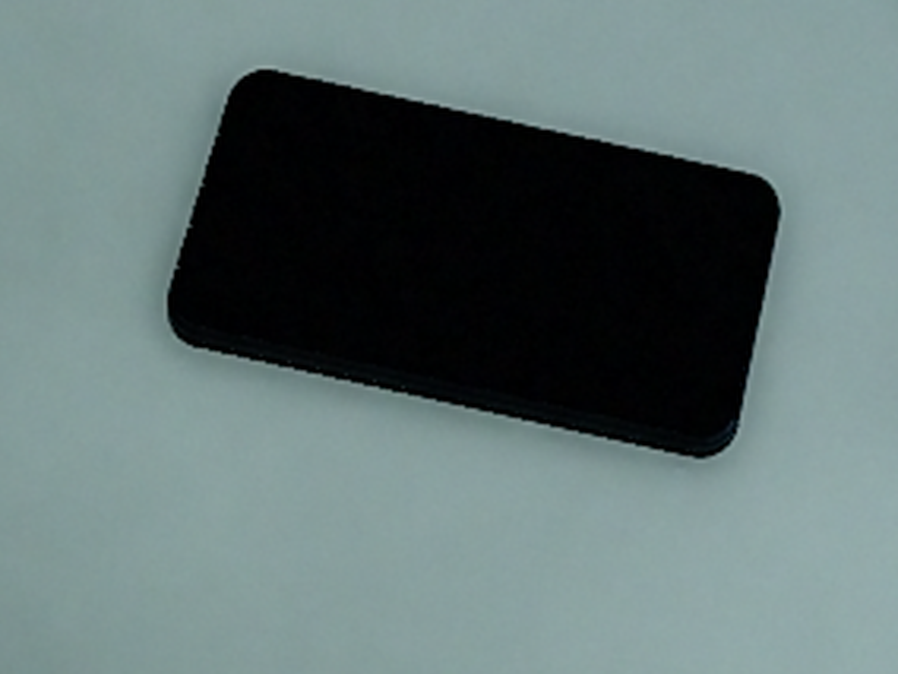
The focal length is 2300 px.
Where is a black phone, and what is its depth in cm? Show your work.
Position in the image: (507, 257)
Edges: (196, 198), (758, 323)
Span in pixels = sqrt((758 - 196)^2 + (323 - 198)^2) = 576 px
Actual span: about 15.1 cm
Depth = focal length * actual span / span in pixels = 2300 * 15.1 / 576 = 60.3 cm
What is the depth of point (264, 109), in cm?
61.6
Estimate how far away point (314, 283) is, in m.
0.597
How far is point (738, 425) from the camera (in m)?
0.597
